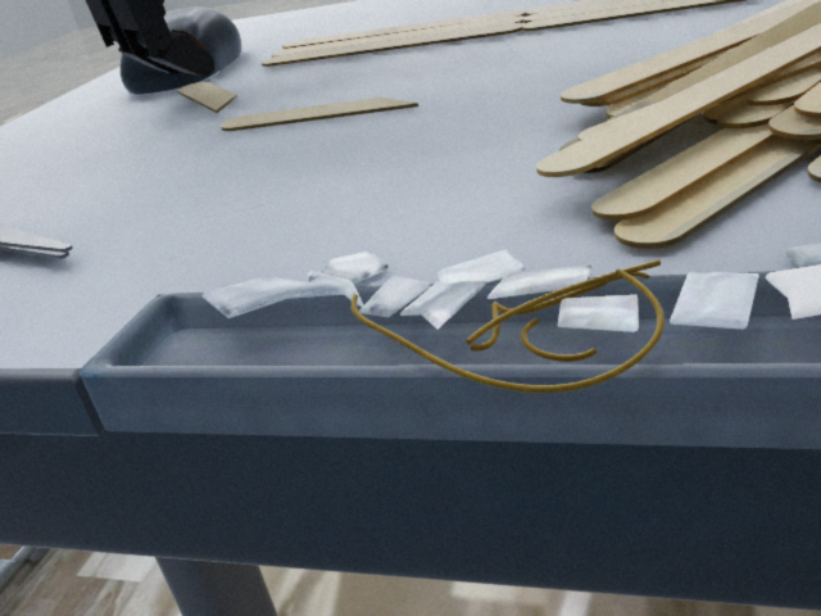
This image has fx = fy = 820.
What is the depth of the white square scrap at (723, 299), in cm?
15.7
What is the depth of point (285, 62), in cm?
45.8
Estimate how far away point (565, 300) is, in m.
0.175
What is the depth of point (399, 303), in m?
0.188
